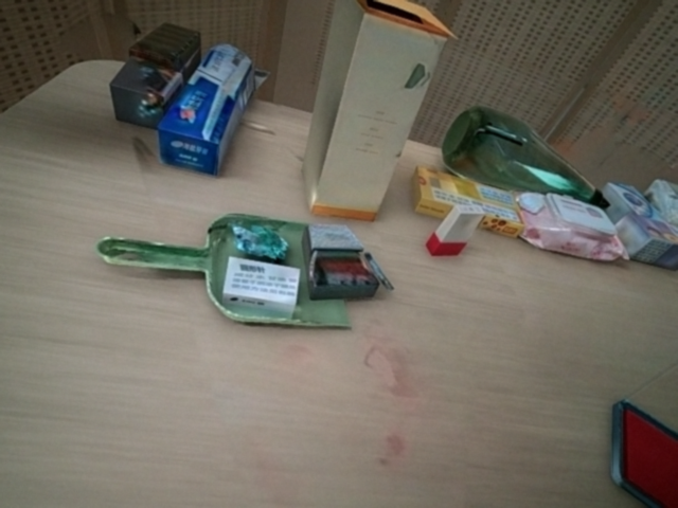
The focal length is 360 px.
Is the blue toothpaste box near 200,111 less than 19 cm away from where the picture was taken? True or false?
false
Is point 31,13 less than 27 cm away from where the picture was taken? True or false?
false
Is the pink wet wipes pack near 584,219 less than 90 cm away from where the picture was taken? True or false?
true
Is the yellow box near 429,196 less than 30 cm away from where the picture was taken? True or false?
false
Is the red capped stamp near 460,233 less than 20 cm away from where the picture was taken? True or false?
false
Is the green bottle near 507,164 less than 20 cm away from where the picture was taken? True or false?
false
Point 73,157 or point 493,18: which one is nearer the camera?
point 73,157
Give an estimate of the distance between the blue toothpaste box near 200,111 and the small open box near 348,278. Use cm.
25.6
